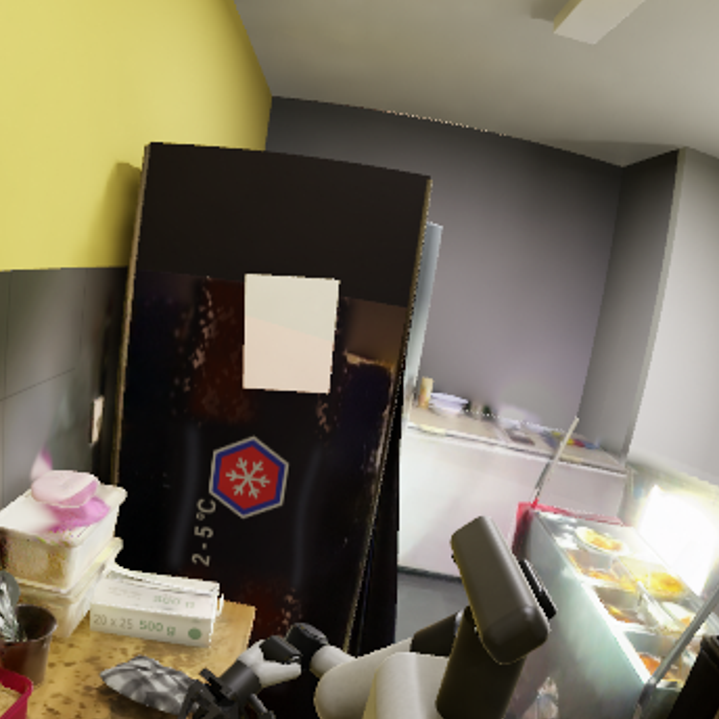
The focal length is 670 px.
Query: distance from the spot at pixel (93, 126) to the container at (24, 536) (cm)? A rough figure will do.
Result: 96 cm
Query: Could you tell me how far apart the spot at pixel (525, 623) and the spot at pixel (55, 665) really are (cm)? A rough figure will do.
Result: 101 cm
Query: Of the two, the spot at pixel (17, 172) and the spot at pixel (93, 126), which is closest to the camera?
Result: the spot at pixel (17, 172)
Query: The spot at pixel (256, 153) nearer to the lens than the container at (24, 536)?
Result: no
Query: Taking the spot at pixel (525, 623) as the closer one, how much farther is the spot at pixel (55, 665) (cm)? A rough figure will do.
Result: 65 cm
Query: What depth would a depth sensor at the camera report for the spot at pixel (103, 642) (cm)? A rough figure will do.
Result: 115 cm
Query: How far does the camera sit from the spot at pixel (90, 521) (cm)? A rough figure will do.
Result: 118 cm
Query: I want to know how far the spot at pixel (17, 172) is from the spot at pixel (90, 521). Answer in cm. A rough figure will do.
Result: 69 cm
